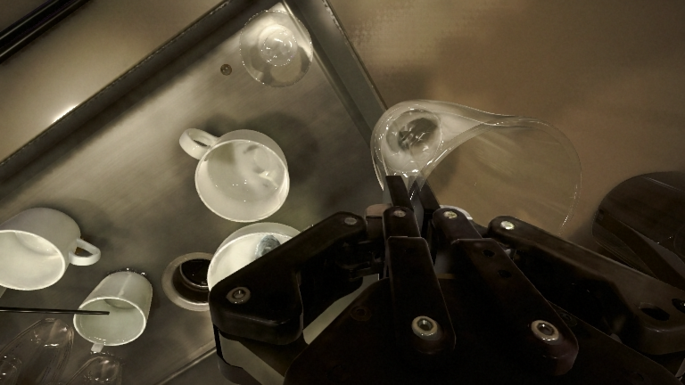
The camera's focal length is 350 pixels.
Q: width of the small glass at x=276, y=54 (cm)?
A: About 7.5 cm, judging by the image.
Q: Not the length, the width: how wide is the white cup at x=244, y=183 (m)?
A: roughly 0.110 m
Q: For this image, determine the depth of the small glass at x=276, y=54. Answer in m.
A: The depth is 0.420 m.
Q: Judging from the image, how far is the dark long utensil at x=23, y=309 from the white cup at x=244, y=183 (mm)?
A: approx 318 mm
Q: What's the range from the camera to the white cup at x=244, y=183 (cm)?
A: Roughly 46.6 cm.
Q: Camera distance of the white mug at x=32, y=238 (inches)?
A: Maybe 18.5 in.
